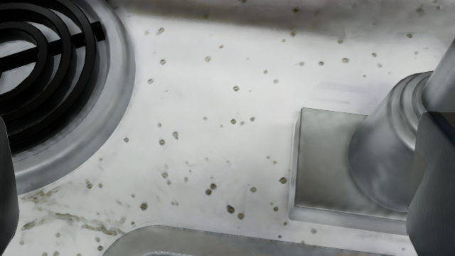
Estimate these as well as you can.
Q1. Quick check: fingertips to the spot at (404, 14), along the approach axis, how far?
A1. 21.3 centimeters.

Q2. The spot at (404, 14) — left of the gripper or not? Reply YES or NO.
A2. NO.

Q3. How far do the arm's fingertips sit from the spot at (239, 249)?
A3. 14.8 centimeters.

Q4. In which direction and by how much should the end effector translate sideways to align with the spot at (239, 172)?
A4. Right 0.8 centimeters.

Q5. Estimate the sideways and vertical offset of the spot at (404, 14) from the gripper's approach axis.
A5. Right 10.3 centimeters / down 1.2 centimeters.

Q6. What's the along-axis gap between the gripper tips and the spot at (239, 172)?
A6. 14.0 centimeters.

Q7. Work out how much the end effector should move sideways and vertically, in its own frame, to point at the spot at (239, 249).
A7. Right 0.8 centimeters / down 9.8 centimeters.

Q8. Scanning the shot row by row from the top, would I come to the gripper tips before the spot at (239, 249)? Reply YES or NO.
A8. YES.

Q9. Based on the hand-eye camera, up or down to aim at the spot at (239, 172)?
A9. Down.

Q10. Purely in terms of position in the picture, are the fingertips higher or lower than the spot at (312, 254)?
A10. Higher.

